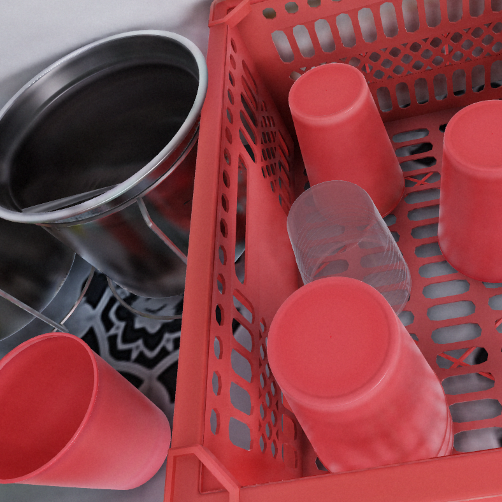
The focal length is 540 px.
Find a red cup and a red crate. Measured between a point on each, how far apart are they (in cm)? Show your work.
Red cup: at (64, 437), depth ≈ 33.9 cm
Red crate: at (201, 476), depth ≈ 19.9 cm
Offset in the image plane ≈ 12.7 cm
Depth offset = 33.9 - 19.9 = 14.0 cm
Straight-line distance = sqrt(offset in the image plane^2 + depth offset^2) = sqrt(12.7^2 + 14.0^2) = 18.9 cm
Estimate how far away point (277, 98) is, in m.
0.44
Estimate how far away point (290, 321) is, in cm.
21.2
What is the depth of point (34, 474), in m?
0.26
